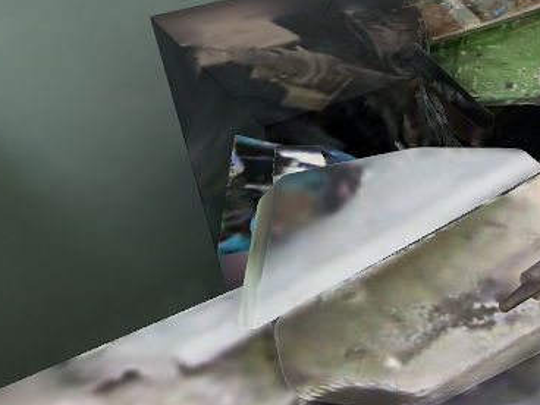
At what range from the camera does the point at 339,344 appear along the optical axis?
141 mm

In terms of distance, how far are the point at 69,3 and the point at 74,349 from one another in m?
0.632

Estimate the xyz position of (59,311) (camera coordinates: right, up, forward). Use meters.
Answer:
(-0.372, -0.200, 1.053)

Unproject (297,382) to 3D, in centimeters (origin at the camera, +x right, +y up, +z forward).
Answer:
(0.7, -4.7, 14.2)

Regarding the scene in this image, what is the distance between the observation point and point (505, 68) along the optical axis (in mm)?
528

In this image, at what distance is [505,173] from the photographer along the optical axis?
163mm

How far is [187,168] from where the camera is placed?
101.4 centimetres

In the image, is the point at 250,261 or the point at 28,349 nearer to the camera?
the point at 250,261

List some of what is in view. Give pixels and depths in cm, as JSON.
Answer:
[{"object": "slab", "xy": [392, 203], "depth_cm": 15.1}]

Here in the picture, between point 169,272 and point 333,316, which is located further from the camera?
point 169,272

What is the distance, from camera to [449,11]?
0.596 metres

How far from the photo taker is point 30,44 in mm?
822

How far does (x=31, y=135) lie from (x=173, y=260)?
34.4cm

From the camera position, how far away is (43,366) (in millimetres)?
1098

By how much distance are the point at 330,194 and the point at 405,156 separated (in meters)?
0.027

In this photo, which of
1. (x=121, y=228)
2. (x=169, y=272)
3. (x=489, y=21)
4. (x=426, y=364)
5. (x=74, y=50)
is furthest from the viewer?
(x=169, y=272)

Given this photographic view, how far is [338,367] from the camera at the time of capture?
0.443 ft

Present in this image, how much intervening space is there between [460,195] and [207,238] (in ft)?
3.189
